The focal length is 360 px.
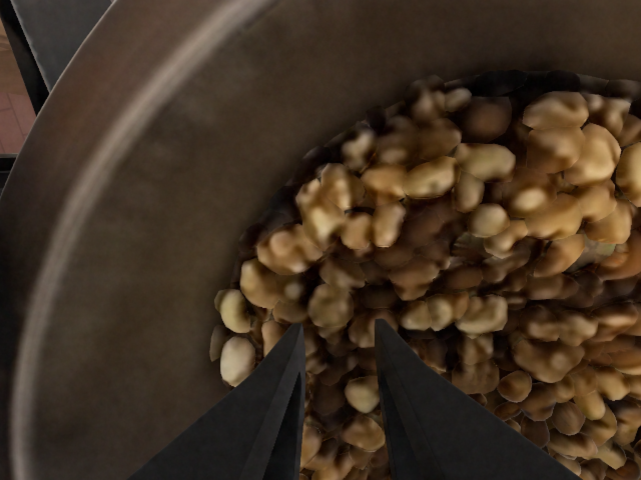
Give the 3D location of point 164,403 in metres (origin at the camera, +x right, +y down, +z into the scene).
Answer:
(-0.052, 0.055, 0.124)

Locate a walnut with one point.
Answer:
(327,307)

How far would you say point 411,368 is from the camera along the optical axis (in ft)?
0.25

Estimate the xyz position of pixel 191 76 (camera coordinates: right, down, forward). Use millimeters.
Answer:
(-21, -27, 62)

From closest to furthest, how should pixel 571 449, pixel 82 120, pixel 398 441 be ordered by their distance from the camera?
pixel 82 120 < pixel 398 441 < pixel 571 449

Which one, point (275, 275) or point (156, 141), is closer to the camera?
point (156, 141)

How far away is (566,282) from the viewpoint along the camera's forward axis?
0.415ft

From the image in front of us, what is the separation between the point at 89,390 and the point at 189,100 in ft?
0.26

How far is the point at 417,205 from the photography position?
0.11m

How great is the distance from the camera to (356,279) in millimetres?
126

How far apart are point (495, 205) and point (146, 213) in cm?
9.6

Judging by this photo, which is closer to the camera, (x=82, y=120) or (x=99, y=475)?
(x=82, y=120)

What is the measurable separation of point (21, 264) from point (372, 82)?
0.09m

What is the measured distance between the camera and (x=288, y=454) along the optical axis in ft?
0.30

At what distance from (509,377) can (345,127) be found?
0.13 metres

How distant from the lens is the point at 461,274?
13.1cm

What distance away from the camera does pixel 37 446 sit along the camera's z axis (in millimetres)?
88

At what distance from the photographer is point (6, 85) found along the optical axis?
0.91m
